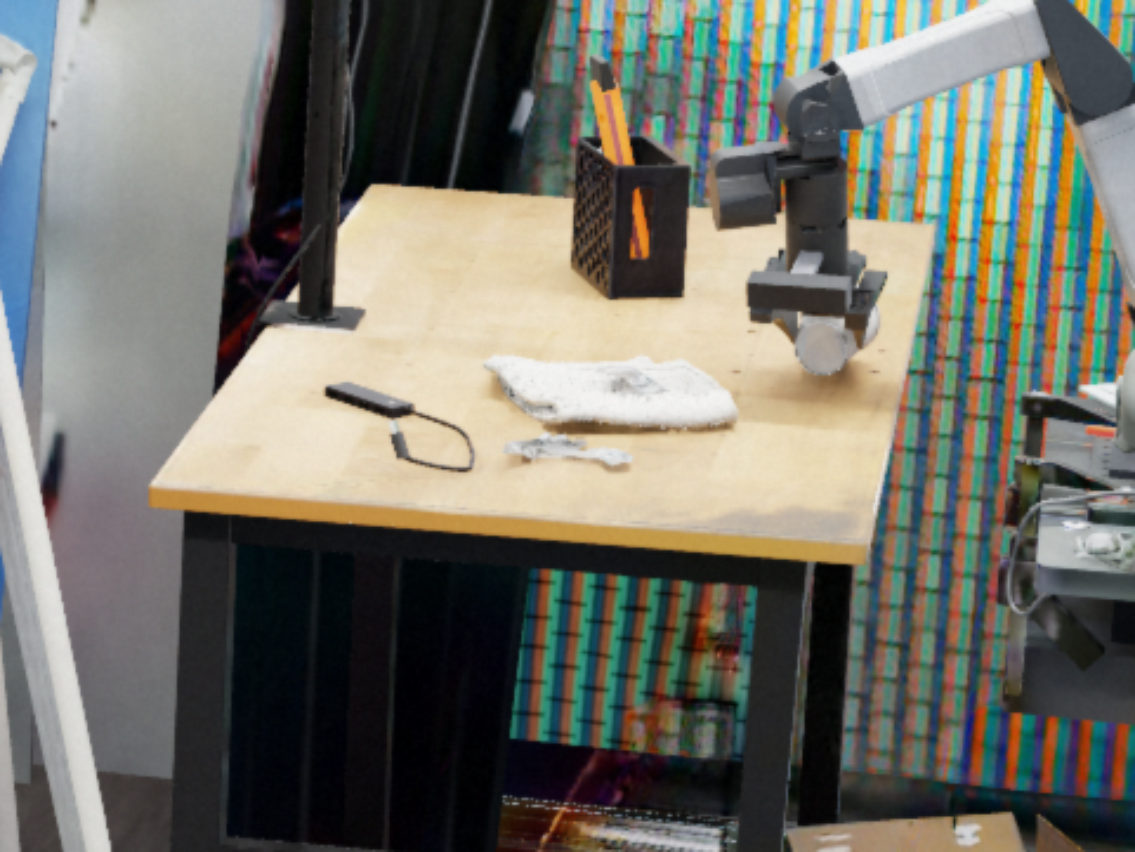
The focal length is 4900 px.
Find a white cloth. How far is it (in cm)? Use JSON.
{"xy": [546, 402], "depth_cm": 432.8}
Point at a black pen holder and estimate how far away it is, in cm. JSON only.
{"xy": [612, 270], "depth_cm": 476.9}
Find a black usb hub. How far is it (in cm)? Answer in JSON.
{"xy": [352, 397], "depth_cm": 436.1}
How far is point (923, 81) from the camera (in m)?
4.361
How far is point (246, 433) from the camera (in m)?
4.266
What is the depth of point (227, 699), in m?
4.210
